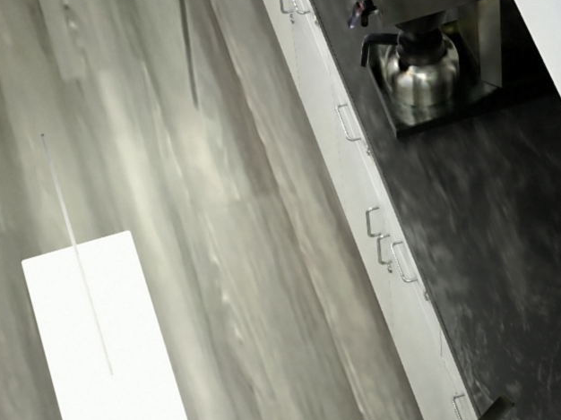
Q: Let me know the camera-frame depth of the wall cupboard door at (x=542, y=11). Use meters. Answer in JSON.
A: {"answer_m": 3.90}
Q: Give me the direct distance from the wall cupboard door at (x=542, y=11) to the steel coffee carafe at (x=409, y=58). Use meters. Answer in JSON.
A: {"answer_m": 0.57}
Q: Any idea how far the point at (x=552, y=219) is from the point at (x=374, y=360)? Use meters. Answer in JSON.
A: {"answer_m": 0.99}
